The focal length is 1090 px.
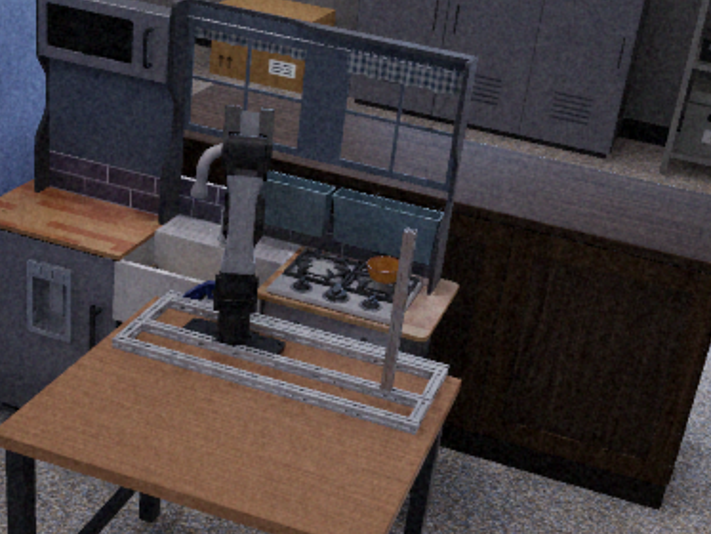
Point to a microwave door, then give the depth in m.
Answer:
[117,50], 2.450 m

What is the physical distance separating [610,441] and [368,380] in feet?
2.856

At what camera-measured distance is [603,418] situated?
2641mm

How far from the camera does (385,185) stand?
2581mm

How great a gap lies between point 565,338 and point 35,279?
1245 mm

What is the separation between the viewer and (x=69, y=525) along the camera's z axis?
7.853 feet

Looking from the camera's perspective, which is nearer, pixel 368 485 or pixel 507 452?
pixel 368 485

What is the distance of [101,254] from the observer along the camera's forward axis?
2.423 meters

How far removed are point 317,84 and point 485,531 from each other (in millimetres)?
1096

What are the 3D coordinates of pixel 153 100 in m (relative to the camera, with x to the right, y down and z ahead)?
(-0.463, -0.383, 2.513)

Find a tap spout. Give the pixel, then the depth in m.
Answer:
(203,166), 2.365 m

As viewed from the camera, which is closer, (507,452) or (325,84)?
(325,84)

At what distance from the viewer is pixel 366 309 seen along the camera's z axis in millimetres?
2288

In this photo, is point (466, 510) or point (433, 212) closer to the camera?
point (433, 212)

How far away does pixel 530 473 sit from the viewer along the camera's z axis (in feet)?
9.055

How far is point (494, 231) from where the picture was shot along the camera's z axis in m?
2.540

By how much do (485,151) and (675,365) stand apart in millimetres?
765

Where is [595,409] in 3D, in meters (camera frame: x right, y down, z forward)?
(0.585, 0.346, 2.638)

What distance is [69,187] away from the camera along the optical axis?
8.803 feet
